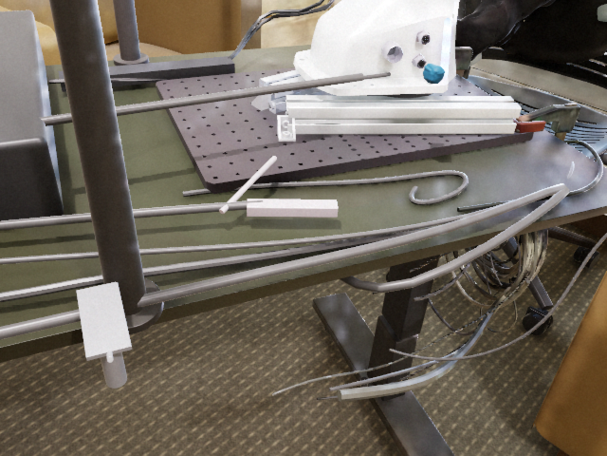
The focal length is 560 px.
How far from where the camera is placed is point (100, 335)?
0.392 meters

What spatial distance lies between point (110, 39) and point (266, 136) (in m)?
1.483

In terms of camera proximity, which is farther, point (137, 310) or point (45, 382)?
point (45, 382)

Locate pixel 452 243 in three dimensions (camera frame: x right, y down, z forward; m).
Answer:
(0.153, 0.016, 0.575)

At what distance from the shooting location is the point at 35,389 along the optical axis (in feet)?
4.166

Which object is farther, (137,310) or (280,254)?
(280,254)

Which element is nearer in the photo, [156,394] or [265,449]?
[265,449]

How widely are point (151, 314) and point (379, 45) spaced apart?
42.9cm

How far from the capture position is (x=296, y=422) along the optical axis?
4.060 ft

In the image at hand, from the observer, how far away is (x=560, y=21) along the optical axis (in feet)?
4.373

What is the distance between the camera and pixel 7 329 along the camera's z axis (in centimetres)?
41.4

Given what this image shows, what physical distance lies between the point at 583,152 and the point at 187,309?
115.4 cm

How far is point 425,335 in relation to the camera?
1466mm

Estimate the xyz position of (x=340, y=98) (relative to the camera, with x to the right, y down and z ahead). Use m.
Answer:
(0.048, -0.165, 0.716)

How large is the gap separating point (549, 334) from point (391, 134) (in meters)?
1.021

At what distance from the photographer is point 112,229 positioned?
40.1cm

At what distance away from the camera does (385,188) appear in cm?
64.9
